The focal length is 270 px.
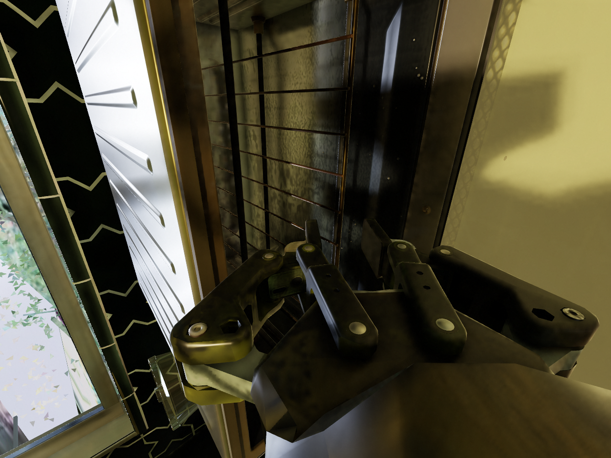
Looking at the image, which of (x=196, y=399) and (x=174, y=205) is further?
(x=174, y=205)

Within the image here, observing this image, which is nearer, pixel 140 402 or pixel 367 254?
pixel 367 254

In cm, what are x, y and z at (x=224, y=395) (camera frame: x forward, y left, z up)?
(8.6, 2.6, -5.2)

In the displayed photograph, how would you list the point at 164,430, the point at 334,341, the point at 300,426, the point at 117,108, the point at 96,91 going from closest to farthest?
1. the point at 300,426
2. the point at 334,341
3. the point at 117,108
4. the point at 96,91
5. the point at 164,430

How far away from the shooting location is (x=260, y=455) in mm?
210

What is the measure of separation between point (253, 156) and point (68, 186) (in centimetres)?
29.0

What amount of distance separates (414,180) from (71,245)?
20.62 inches

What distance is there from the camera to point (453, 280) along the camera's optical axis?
0.133 metres

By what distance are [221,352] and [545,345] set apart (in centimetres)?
10.0

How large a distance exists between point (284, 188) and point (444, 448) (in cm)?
35.2

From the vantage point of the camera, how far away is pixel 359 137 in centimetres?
25.8

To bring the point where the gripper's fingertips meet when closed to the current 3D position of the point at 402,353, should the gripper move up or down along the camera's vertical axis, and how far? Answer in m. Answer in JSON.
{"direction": "down", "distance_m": 0.033}

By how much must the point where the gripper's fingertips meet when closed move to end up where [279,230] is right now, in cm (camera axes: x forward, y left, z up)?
(23.5, 6.1, 0.1)

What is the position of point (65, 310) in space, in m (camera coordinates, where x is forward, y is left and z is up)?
(0.526, 0.464, -0.158)

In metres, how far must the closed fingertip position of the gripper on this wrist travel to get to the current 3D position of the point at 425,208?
0.085

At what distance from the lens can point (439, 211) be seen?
0.208m

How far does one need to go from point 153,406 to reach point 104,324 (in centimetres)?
28.5

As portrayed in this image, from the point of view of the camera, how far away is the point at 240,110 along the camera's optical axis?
15.36 inches

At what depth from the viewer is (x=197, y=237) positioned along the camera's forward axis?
0.115 metres

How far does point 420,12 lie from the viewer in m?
0.187

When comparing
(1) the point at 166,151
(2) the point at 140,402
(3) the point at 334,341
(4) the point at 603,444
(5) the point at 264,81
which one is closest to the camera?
(4) the point at 603,444

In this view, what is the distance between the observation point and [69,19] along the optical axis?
0.206 metres

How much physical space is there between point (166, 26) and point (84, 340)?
2.298 feet

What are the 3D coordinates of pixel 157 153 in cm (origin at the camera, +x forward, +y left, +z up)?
(11.1, 6.1, 3.1)

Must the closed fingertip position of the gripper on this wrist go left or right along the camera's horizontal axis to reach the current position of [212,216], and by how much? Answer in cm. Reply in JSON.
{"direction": "left", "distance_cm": 6.2}

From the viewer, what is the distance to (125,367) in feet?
1.890

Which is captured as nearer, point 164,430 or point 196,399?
point 196,399
